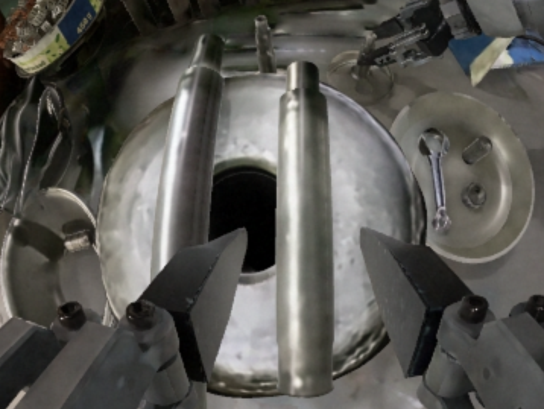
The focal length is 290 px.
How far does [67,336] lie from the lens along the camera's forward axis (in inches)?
1.43

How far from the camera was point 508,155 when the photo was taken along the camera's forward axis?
1.024 feet

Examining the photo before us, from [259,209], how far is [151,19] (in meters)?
0.433

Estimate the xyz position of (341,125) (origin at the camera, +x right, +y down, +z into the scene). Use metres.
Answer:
(0.034, -0.039, 0.139)

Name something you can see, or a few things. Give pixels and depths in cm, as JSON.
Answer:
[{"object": "long steel rod", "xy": [195, 126], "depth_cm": 12.0}]

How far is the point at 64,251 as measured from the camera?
35.9 cm

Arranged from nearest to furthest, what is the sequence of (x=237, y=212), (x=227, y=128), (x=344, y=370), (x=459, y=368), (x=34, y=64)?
(x=459, y=368)
(x=344, y=370)
(x=227, y=128)
(x=237, y=212)
(x=34, y=64)

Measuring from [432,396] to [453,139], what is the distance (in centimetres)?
39.6

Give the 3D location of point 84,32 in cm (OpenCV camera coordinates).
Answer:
(-32.8, -27.5, 36.1)

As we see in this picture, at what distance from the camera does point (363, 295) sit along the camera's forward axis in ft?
0.392

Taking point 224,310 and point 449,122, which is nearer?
point 224,310

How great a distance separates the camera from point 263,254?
9.34 inches

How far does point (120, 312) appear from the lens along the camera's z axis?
5.02 inches

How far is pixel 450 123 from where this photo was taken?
1.136 feet

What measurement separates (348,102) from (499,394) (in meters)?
0.143

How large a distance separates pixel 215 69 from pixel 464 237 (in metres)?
0.345

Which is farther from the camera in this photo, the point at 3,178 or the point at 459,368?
the point at 3,178

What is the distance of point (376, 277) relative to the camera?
0.081 m
